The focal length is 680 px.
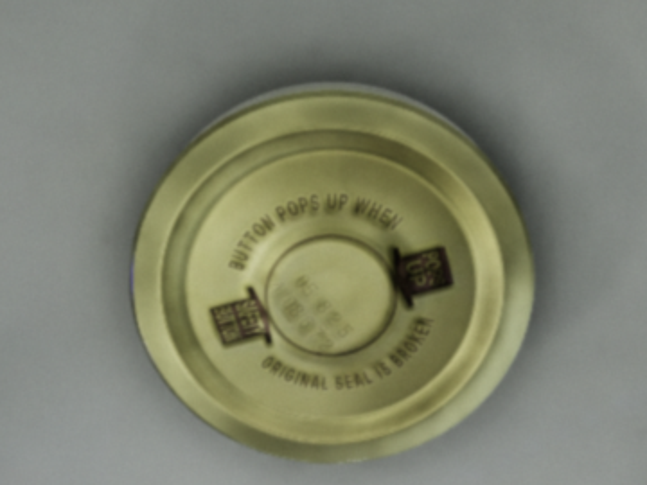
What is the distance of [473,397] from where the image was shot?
0.116 metres

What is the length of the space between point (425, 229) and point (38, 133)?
0.214 feet

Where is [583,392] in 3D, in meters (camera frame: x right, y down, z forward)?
(0.049, 0.028, 0.128)

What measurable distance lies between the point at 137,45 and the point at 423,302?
6.1 cm

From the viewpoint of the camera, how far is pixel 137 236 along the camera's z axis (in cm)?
10.7

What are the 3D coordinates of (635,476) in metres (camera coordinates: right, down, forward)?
(0.062, 0.046, 0.135)

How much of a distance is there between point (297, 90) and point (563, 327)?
65 millimetres

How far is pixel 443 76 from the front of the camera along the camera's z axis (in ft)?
0.358

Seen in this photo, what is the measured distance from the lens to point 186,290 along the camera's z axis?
4.36 inches

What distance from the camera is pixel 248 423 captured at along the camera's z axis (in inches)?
4.62

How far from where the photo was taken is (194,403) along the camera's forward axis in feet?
0.382

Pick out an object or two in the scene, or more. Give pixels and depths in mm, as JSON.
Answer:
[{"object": "gold lid", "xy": [360, 255], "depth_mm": 108}]

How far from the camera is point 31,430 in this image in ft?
0.433

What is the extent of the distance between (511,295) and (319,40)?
51 millimetres

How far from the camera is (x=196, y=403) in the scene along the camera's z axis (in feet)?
0.382
